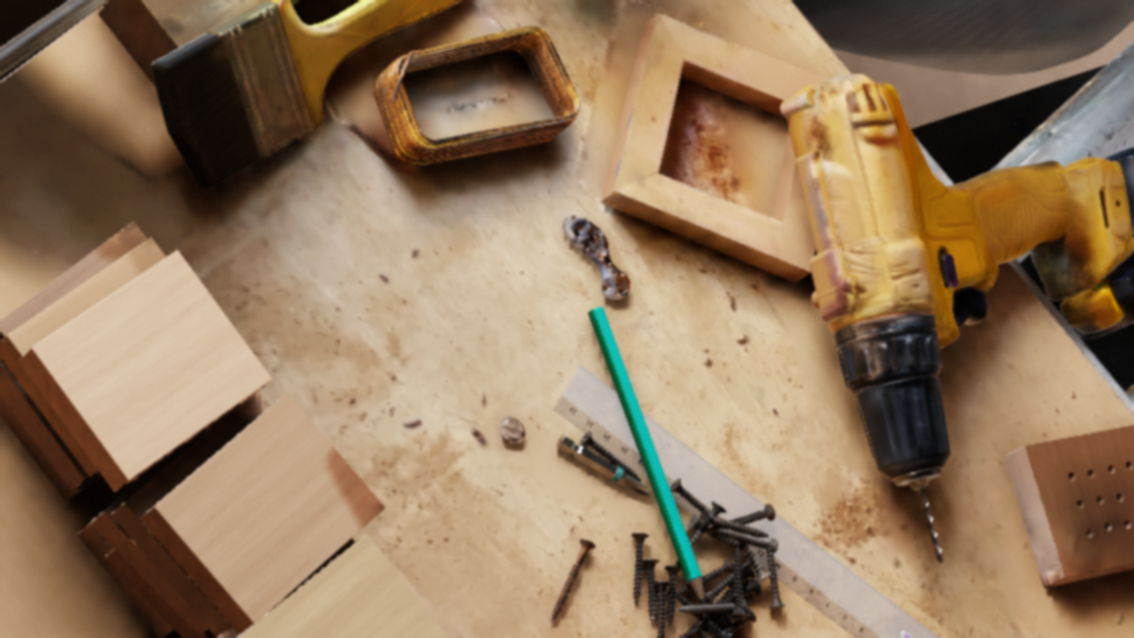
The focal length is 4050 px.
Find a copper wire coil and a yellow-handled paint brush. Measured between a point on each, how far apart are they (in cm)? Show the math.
Copper wire coil: at (558, 86), depth ≈ 187.8 cm
Yellow-handled paint brush: at (211, 112), depth ≈ 177.5 cm
Difference across the image ≈ 15.3 cm
Depth difference = 187.8 - 177.5 = 10.3 cm
Distance = √(difference across the image² + depth difference²) = √(15.3² + 10.3²) = 18.4 cm
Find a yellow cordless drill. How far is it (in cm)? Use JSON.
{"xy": [879, 203], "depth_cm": 188.2}
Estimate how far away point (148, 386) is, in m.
1.659
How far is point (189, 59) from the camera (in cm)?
176.2
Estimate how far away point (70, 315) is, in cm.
167.5
